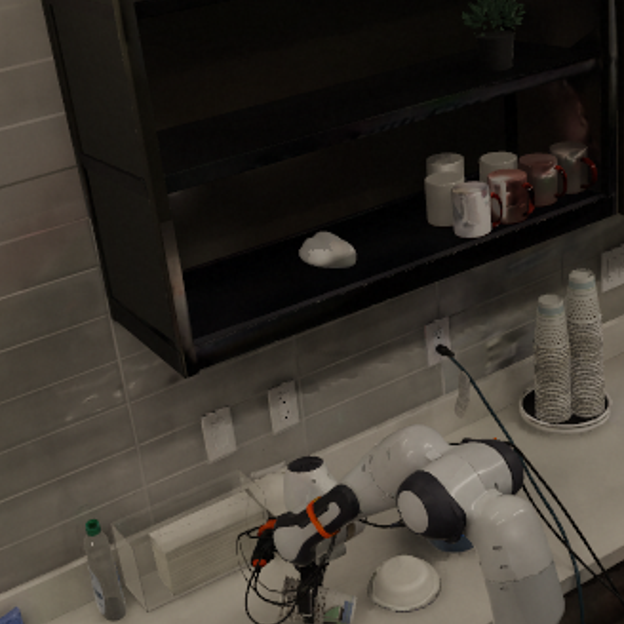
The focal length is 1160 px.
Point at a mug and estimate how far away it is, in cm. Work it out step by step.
Position in the image: (567, 156)
Opposite edges: (564, 143), (584, 189)
Apparent span = √((584 - 564)² + (189 - 143)²) = 50 px
True span ≈ 11.1 cm
Distance from the camera = focal length · true span / apparent span = 1160 · 11.1 / 50 = 257.5 cm
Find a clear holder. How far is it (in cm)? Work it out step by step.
Position in the image: (202, 556)
Opposite edges: (119, 571), (265, 509)
Apparent span = √((265 - 119)² + (571 - 509)²) = 159 px
True span ≈ 33.4 cm
Distance from the camera = focal length · true span / apparent span = 1160 · 33.4 / 159 = 243.7 cm
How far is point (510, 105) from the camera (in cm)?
268.2
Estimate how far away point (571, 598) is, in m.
2.451
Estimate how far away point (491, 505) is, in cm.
173.9
